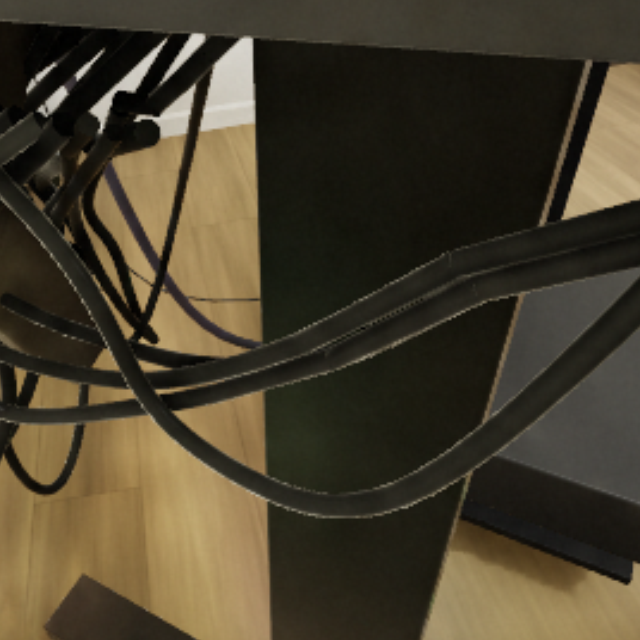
**Question:** Of the spot at pixel x=349, y=56 and the black tubes seen at x=550, y=273, which one is farther from the camera?
**Answer:** The spot at pixel x=349, y=56 is the farther one.

**Question:** how far apart the spot at pixel x=595, y=251 and the spot at pixel x=304, y=409
No need to be exact.
**Answer:** It comes to 6 inches.

**Question:** What distance is the spot at pixel x=318, y=106 from the camera at? No need to be exact.
**Answer:** 7 inches.

**Question:** How much greater is the camera distance to the spot at pixel x=235, y=230 than to the spot at pixel x=607, y=385? No need to be exact.
**Answer:** The spot at pixel x=235, y=230 sits 21 inches further back.

**Question:** Give me the range from the camera to the spot at pixel x=8, y=314. No need to be exact.
**Answer:** It's about 8 inches away.

